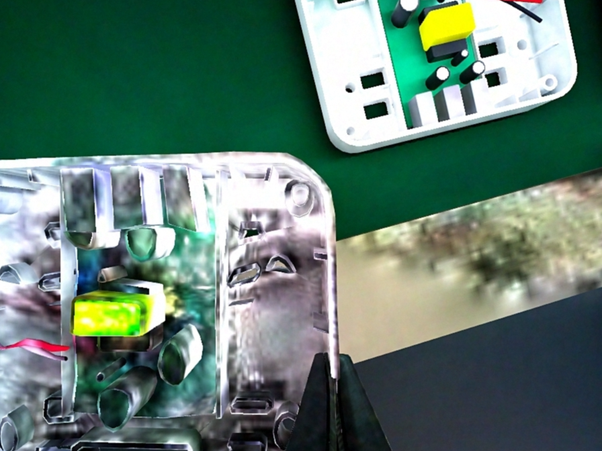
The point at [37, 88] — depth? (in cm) Approximately 17.0 cm.
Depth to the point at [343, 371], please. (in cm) It's 9.2 cm away.
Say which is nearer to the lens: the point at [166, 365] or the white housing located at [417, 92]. The point at [166, 365] is nearer the lens.
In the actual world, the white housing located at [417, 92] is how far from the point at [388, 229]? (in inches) Roughly 2.3 in.
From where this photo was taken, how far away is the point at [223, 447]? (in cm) Somewhere near 11.2 cm.
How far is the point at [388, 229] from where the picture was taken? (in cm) Close to 16.9 cm.
